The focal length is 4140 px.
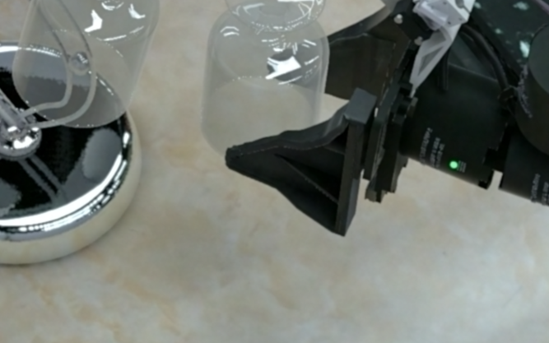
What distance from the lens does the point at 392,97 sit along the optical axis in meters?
2.23

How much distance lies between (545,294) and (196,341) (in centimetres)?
21.2

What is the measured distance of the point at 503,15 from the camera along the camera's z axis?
257.0 cm

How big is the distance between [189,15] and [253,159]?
0.27 m

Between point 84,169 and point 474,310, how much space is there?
0.806ft

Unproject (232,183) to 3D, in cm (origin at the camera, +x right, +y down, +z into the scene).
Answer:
(-2.5, 0.7, 248.7)

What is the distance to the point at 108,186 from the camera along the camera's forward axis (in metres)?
2.45

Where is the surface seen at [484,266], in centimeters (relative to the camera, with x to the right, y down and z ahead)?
(12.5, 5.7, 246.9)

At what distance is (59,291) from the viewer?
2434 millimetres

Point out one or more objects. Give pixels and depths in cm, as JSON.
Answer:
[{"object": "clear wine glass", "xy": [254, 84], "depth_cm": 227.2}]

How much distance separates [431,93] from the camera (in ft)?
7.42

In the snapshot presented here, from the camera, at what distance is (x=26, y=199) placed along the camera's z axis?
8.001ft

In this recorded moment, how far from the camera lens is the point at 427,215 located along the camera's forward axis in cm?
248.6

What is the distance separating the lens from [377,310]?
244.5 cm

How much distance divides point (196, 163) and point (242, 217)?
0.154 ft
